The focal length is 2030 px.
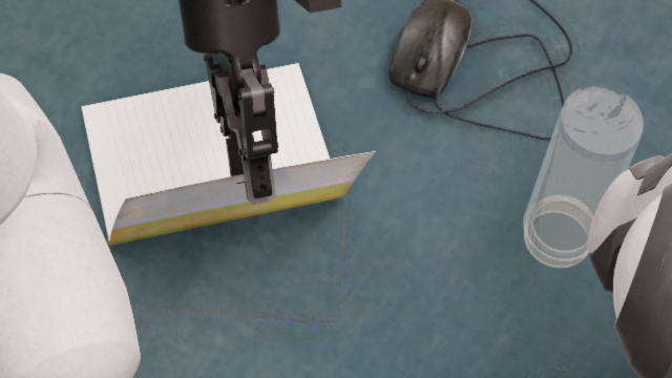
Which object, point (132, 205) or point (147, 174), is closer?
point (132, 205)

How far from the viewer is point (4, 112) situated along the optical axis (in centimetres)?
117.2

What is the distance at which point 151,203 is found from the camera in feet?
5.34

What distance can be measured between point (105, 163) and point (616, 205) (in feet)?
1.83

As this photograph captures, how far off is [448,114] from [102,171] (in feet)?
1.04

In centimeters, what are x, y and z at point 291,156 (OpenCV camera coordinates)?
(-3.9, -2.8, 178.6)

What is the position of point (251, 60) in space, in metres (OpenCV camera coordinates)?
(-0.064, -0.097, 1.540)

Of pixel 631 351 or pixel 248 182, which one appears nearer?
pixel 631 351

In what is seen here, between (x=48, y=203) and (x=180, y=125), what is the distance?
505mm

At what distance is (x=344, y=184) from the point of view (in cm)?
172.9

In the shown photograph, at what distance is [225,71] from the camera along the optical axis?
156.4 cm

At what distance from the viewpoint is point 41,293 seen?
1255 millimetres

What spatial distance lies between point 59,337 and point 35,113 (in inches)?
6.27

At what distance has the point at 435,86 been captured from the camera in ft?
5.98

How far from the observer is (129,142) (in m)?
1.78

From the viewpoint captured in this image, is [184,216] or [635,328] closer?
[635,328]

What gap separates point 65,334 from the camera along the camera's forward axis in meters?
1.25
